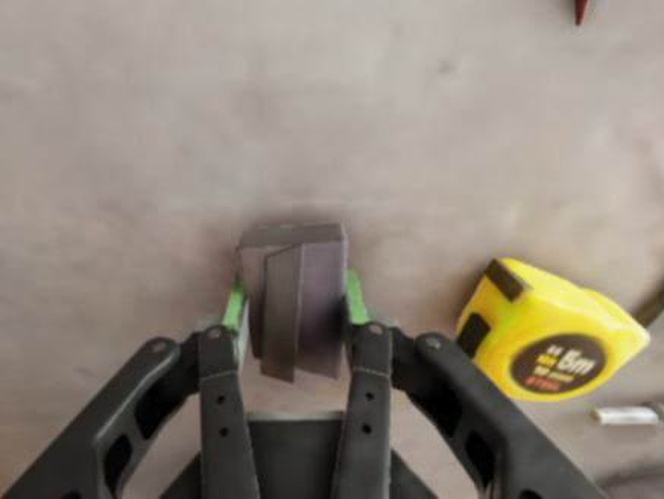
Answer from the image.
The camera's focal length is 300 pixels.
The estimated width of the dark rectangular block seen at [284, 324] is 4cm.
Based on the photo, the length of the dark rectangular block seen at [284, 324] is estimated at 7cm.
